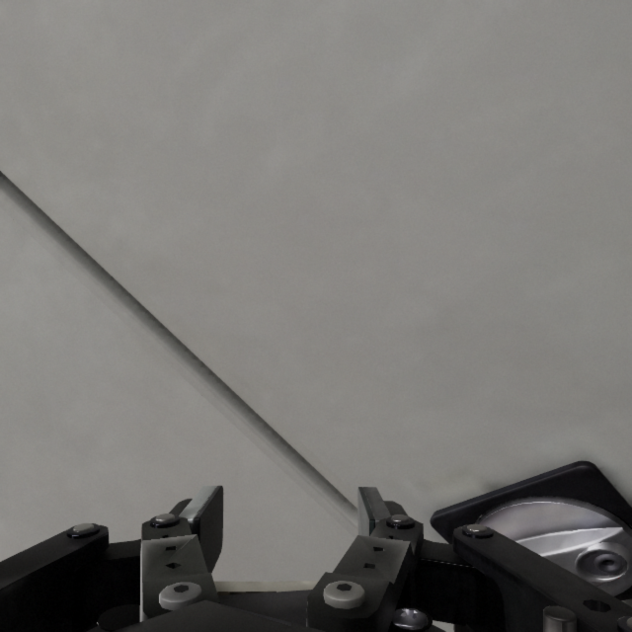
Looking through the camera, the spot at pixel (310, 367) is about 241 millimeters away.
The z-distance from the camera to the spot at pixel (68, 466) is 338 millimeters.
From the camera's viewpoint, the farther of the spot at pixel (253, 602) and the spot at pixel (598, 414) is the spot at pixel (598, 414).
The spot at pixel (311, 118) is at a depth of 182 millimeters.
